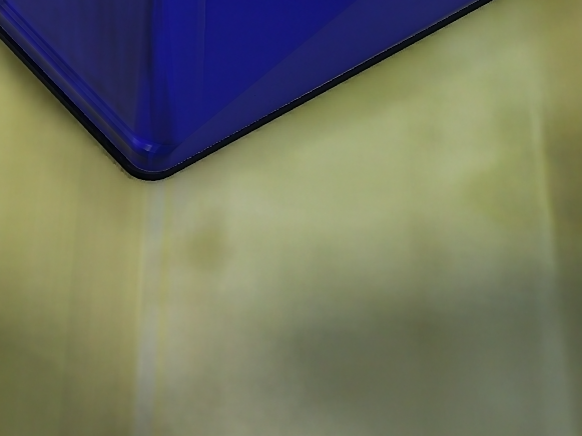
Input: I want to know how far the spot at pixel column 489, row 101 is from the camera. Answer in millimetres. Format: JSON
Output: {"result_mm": 473}
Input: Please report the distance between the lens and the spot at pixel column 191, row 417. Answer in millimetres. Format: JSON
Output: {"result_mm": 416}
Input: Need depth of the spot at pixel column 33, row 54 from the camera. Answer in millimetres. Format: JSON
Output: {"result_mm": 468}
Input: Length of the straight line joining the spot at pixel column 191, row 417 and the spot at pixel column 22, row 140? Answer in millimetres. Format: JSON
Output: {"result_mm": 79}
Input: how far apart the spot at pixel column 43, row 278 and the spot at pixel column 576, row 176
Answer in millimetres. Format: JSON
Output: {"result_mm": 115}
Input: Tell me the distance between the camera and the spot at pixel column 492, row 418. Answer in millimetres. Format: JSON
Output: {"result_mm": 420}
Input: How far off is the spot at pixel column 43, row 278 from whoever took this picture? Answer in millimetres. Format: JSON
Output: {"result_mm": 436}
